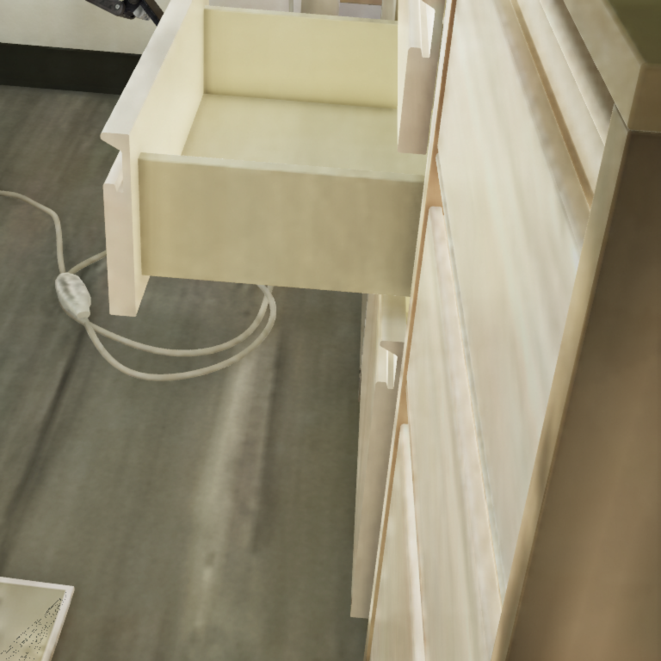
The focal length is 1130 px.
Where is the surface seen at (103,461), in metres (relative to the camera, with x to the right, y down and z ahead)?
(-0.250, 0.145, 1.251)

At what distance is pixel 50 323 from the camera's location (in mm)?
1461

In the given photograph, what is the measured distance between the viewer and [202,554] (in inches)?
45.19

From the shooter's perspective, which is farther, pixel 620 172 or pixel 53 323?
pixel 53 323

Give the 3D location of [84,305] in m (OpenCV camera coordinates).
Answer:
(-0.318, -0.033, 1.468)

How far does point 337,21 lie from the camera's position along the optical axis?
3.499ft

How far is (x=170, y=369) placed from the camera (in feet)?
4.593

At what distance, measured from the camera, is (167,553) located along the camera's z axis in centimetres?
114.5

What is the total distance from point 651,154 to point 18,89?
193.4 centimetres

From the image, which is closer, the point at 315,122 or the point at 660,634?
the point at 660,634

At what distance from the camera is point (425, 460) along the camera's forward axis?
2.169 ft

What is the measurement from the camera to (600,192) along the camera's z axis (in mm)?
297

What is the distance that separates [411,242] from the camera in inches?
32.40

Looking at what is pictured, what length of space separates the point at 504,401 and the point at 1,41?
1.820 metres

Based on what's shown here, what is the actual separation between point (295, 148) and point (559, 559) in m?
0.718

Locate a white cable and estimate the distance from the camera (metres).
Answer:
(75, 301), 1.471 metres

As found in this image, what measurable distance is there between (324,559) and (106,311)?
1.685 feet

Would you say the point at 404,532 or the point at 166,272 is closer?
the point at 404,532
